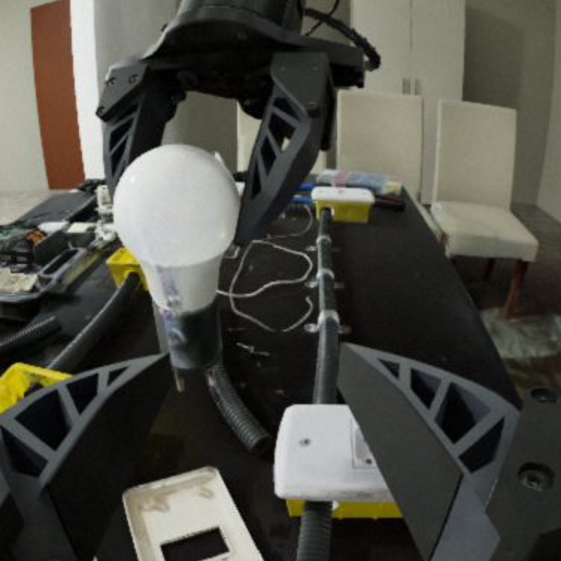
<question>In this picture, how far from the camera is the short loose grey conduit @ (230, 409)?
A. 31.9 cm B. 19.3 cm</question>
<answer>A. 31.9 cm</answer>
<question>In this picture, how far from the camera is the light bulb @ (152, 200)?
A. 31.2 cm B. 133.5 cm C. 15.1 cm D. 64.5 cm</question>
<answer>C. 15.1 cm</answer>
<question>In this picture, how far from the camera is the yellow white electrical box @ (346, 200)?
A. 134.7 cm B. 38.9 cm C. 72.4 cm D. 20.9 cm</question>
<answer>C. 72.4 cm</answer>
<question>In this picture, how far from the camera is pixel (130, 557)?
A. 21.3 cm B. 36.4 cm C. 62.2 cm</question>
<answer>A. 21.3 cm</answer>
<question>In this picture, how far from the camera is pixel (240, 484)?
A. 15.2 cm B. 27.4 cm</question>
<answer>B. 27.4 cm</answer>
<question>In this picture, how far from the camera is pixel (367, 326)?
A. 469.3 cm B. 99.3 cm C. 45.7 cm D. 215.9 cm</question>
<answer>C. 45.7 cm</answer>
